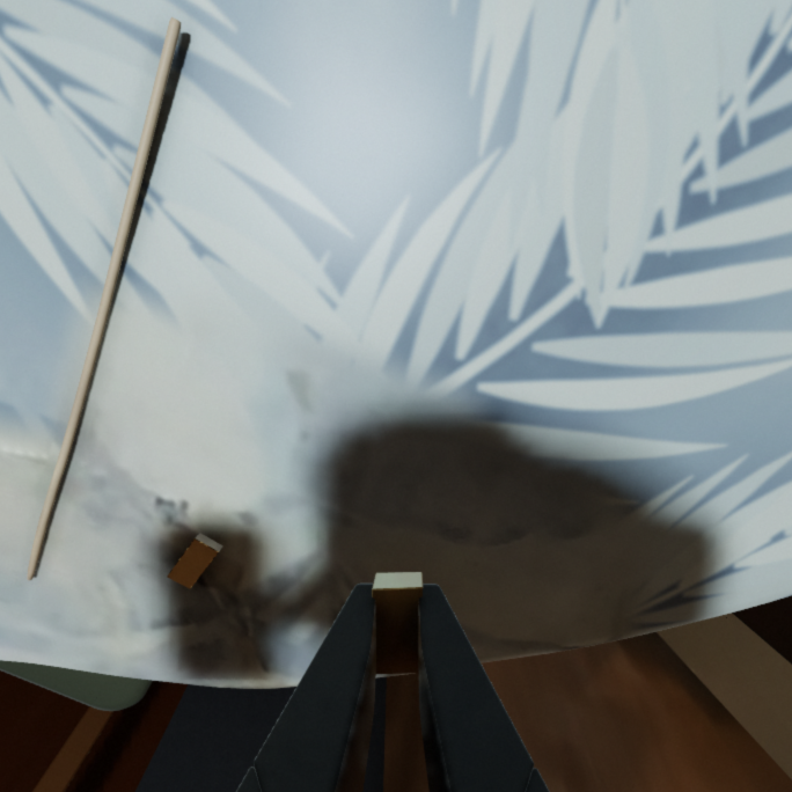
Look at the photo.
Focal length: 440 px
The wooden stick at 70,434: left or right of the hand? -> Left
